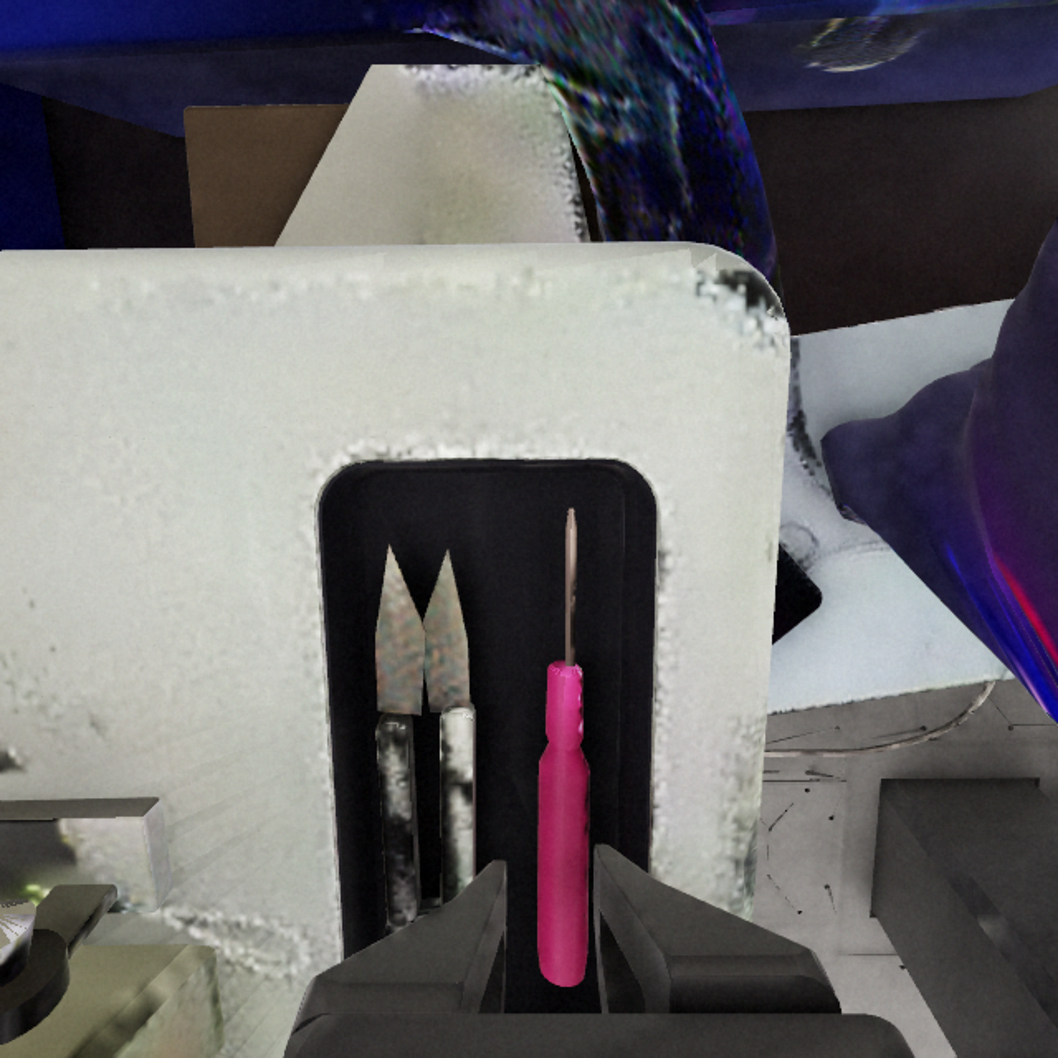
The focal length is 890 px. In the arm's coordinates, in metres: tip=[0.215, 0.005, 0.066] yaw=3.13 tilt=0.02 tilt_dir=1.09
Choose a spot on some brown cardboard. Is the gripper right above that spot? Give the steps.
Brown cardboard: pixel (245, 169)
Spot straight below the gripper: (549, 840)
Gap right in the picture ≈ -0.135 m
Gap up in the picture ≈ 0.182 m
Picture right, in the arm's axes = (cos(yaw), sin(yaw)) = (cos(3.13), sin(3.13)) = (-1.000, 0.012)
Picture up, in the arm's axes = (-sin(yaw), cos(yaw)) = (-0.012, -1.000)
Move = gap right * picture right + gap up * picture up = -0.135 * (-1.000, 0.012) + 0.182 * (-0.012, -1.000) = (0.133, -0.184) m
Target = tip + move = (0.215, 0.005) + (0.133, -0.184) = (0.348, -0.179) m
Distance to move = sqrt(0.133^2 + (-0.184)^2) = 0.227 m
Lined up (within 0.02 m)? 0.227 >= 0.02, so no
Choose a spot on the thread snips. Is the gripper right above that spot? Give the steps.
Thread snips: pixel (407, 635)
Spot straight below the gripper: (549, 840)
Gap right in the picture ≈ -0.030 m
Gap up in the picture ≈ 0.046 m
Picture right, in the arm's axes = (cos(yaw), sin(yaw)) = (cos(3.13), sin(3.13)) = (-1.000, 0.012)
Picture up, in the arm's axes = (-sin(yaw), cos(yaw)) = (-0.012, -1.000)
Move = gap right * picture right + gap up * picture up = -0.030 * (-1.000, 0.012) + 0.046 * (-0.012, -1.000) = (0.029, -0.046) m
Target = tip + move = (0.215, 0.005) + (0.029, -0.046) = (0.244, -0.041) m
Distance to move = sqrt(0.029^2 + (-0.046)^2) = 0.054 m
Lined up (within 0.02 m)? 0.054 >= 0.02, so no
